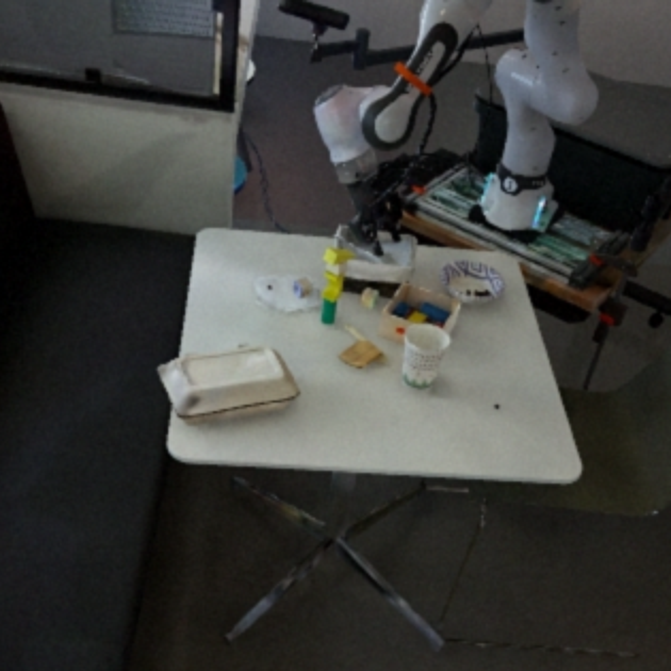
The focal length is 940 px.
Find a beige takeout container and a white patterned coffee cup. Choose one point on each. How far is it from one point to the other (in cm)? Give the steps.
Beige takeout container: pixel (214, 395), depth: about 166.0 cm
White patterned coffee cup: pixel (427, 346), depth: about 185.1 cm
Difference across the image: about 40.4 cm
Depth difference = 185.1 - 166.0 = 19.1 cm
Total distance = sqrt(difference across the image^2 + depth difference^2) = sqrt(40.4^2 + 19.1^2) = 44.7 cm
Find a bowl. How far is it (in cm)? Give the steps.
Position in the image: (478, 271)
Edges: (440, 282), (504, 282)
Size in pixels = 504 - 440 = 64 px
Real size: about 15.1 cm
Depth = focal length * real size / size in pixels = 940 * 15.1 / 64 = 221.8 cm
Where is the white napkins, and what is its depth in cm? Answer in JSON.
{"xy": [282, 290], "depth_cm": 203.1}
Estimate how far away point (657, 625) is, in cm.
243.1
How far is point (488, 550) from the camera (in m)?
2.540
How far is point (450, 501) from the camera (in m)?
2.654
